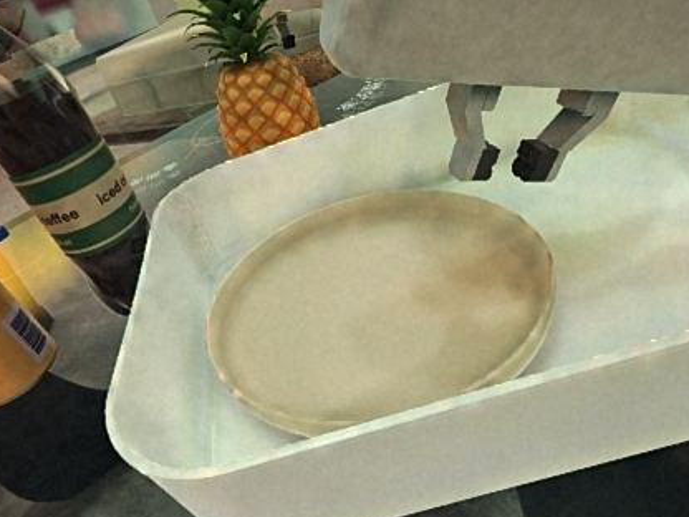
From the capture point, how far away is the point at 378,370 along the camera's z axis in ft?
0.75

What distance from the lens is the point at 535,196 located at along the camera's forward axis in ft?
1.08

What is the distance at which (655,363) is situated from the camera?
0.14 meters

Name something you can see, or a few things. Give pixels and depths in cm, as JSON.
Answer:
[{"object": "beige round plate", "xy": [342, 315], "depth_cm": 26.7}, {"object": "pineapple", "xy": [280, 95], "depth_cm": 36.7}, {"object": "dark bottle", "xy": [65, 159], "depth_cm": 24.6}]

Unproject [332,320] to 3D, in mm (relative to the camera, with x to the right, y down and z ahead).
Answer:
(-9, 38, 266)

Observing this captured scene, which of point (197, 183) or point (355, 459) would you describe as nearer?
point (355, 459)

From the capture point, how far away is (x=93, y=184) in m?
0.26

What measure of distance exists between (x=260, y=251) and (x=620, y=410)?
0.750 ft

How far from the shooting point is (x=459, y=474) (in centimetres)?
15.8

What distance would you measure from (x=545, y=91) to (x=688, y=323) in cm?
20.2

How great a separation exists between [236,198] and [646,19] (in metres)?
0.25

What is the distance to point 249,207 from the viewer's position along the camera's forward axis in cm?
34.4

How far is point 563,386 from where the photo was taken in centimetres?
13.6

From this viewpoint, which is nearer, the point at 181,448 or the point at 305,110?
the point at 181,448

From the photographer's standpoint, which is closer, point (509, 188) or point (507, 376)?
point (507, 376)

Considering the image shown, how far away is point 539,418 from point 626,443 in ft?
0.16

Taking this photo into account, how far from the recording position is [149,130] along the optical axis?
89.72 inches

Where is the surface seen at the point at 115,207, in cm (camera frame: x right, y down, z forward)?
(-15.1, -3.4, 27.5)
